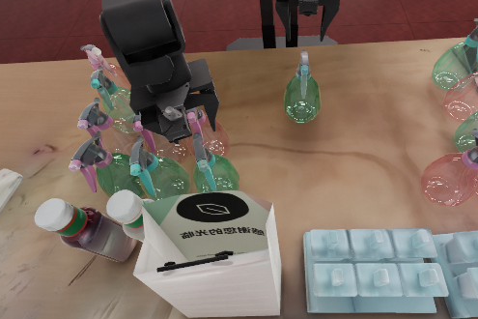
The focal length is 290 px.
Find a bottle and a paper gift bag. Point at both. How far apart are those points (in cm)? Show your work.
Bottle: pixel (94, 228), depth ≈ 44.6 cm
Paper gift bag: pixel (210, 235), depth ≈ 45.1 cm
Offset in the image plane ≈ 17.5 cm
Depth offset = 45.1 − 44.6 = 0.5 cm
Distance = √(offset in the image plane² + depth offset²) = √(17.5² + 0.5²) = 17.5 cm
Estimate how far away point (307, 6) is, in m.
0.390
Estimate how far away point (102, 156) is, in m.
0.515
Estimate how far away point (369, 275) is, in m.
0.436
